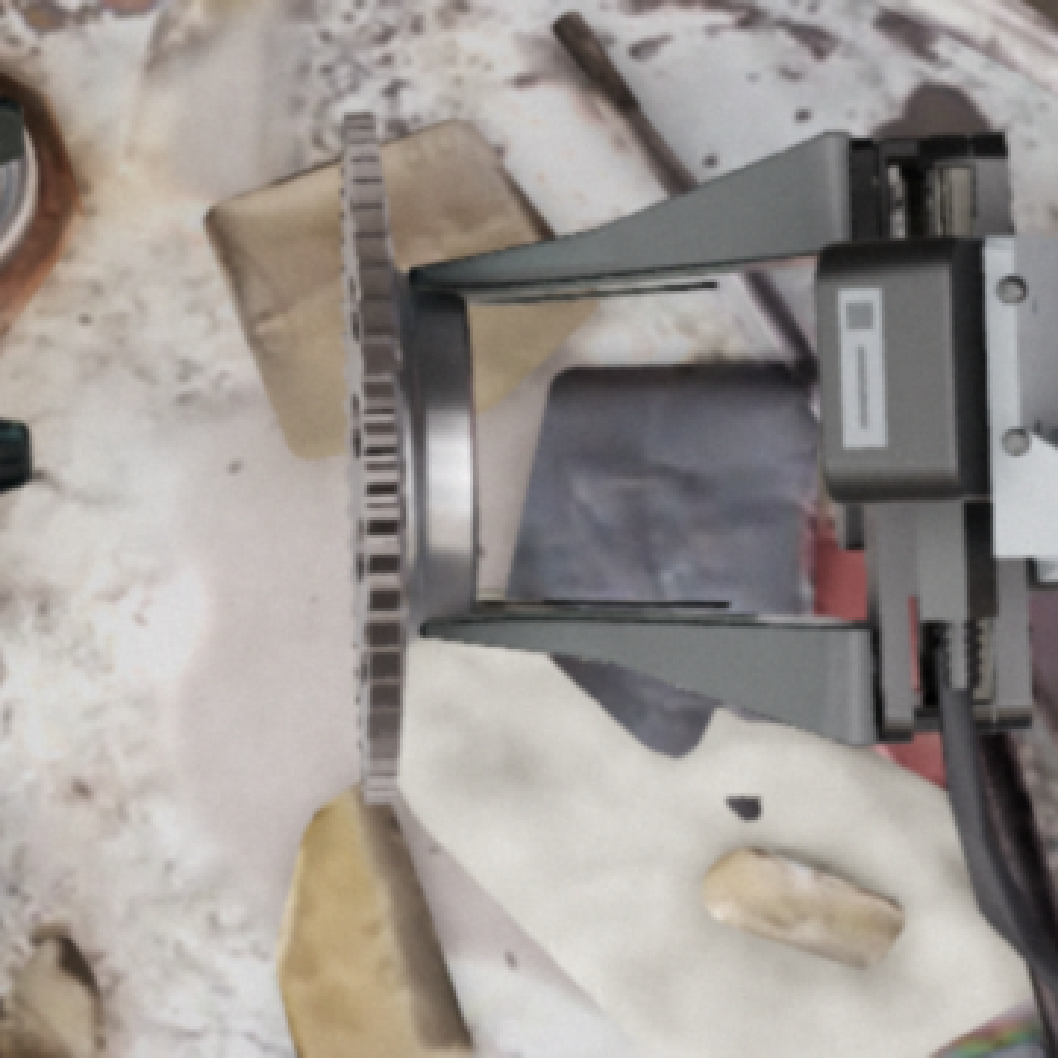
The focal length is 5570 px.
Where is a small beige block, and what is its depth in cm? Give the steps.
Position in the image: (830, 912)
Edges: (708, 873), (892, 943)
Size in the image = sqrt((892 - 708)^2 + (943 - 873)^2) = 197 px
Physical size: about 4.0 cm
Depth = focal length * physical size / size in the image = 5570 * 4.0 / 197 = 113.1 cm
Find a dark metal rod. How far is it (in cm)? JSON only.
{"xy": [580, 39], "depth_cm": 122.8}
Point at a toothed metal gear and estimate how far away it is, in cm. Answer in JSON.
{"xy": [392, 595], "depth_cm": 91.9}
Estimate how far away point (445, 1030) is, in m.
1.109
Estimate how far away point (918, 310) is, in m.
0.876
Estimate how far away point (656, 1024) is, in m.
1.111
